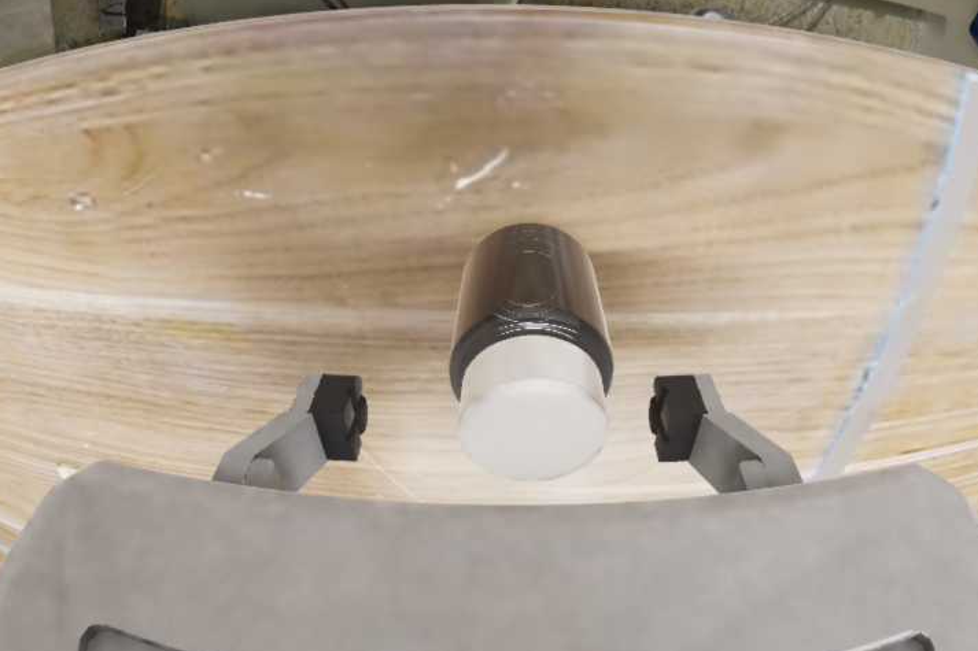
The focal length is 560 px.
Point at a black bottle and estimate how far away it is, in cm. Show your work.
Pixel: (528, 256)
Edges: (457, 313), (602, 308)
Span in pixels = √((602 - 457)² + (313 - 308)²) = 145 px
True span ≈ 4.2 cm
Distance = focal length × true span / span in pixels = 560 × 4.2 / 145 = 16.2 cm
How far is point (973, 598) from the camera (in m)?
0.063
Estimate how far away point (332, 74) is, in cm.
16.6
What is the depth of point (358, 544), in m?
0.085
